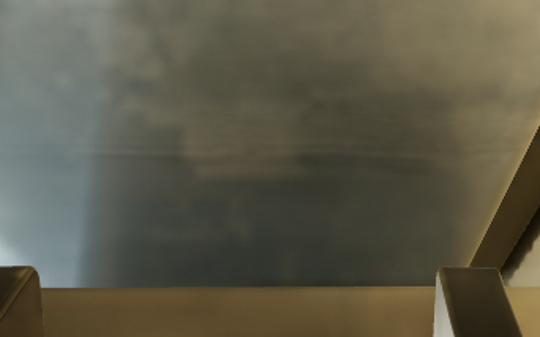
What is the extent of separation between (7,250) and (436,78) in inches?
9.25

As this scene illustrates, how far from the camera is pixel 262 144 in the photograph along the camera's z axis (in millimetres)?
323

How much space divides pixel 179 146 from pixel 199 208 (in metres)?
0.062

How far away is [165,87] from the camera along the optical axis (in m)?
0.286

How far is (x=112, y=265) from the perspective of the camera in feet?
1.521

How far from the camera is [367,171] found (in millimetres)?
344

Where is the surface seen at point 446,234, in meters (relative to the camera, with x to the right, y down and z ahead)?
(0.068, 0.026, 0.410)

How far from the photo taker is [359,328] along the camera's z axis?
0.181 metres

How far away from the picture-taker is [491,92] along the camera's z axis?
0.282 metres

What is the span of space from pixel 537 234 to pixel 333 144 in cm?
14.0

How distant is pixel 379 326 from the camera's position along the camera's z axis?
181 millimetres

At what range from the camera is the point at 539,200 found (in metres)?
0.406

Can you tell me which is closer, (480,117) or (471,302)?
(471,302)

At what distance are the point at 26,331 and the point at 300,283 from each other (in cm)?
37.6

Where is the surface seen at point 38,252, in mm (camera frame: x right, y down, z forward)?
(-95, 34, 447)

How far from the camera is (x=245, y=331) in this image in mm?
182

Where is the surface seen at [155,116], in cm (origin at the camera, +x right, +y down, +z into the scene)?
(-3.2, -1.5, 30.5)

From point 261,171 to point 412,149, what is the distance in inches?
2.05

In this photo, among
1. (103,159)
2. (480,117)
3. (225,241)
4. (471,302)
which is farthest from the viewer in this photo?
(225,241)

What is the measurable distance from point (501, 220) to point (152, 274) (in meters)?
0.156

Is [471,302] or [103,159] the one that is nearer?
[471,302]

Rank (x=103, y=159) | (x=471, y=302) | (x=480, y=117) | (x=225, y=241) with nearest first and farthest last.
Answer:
(x=471, y=302) → (x=480, y=117) → (x=103, y=159) → (x=225, y=241)
